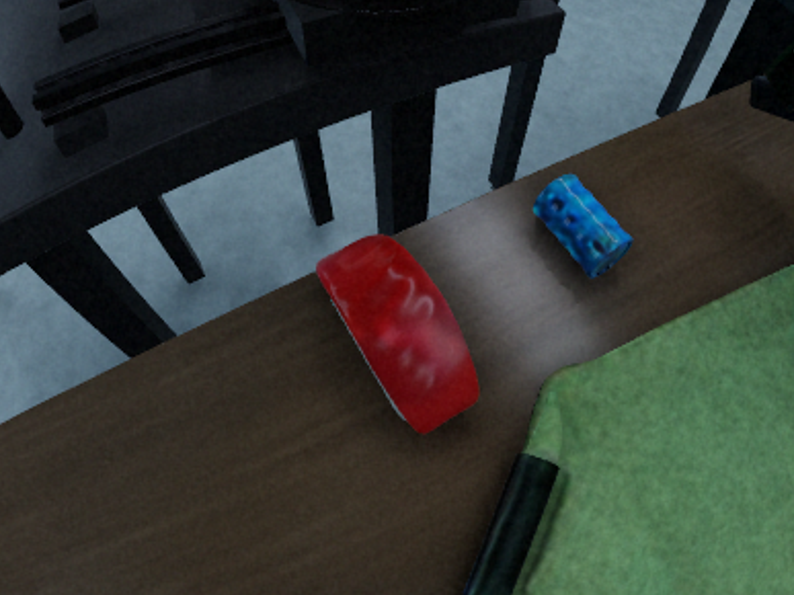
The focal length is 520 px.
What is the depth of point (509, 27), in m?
0.32
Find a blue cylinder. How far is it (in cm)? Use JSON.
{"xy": [598, 239], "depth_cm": 18.1}
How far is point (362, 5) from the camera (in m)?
0.23
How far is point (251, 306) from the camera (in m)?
0.18
